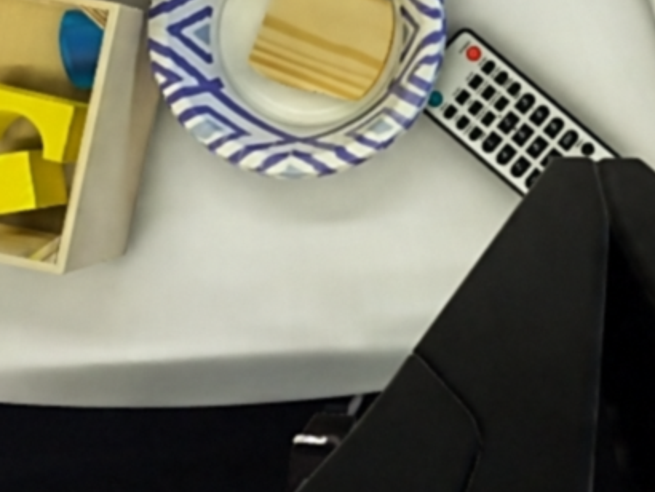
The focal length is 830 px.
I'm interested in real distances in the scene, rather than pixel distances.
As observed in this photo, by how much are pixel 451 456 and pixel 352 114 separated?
1.380 ft

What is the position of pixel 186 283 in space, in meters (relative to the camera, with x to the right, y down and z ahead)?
(-0.074, 0.018, 0.495)

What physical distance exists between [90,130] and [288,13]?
4.45 inches

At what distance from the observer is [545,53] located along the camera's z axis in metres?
0.432

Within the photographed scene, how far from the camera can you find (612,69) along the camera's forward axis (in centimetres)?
42.4

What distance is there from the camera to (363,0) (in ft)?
1.442

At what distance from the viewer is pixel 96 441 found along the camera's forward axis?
1.368 meters

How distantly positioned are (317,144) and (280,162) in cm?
2.1

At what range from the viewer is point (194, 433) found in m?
1.334

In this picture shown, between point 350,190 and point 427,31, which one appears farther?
point 350,190

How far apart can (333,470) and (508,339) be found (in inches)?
0.53

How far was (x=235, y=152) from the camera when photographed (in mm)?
439

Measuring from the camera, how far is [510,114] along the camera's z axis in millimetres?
418

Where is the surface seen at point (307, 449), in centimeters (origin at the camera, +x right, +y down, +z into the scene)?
(-0.6, 8.4, 38.1)

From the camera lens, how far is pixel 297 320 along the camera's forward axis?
1.585 feet
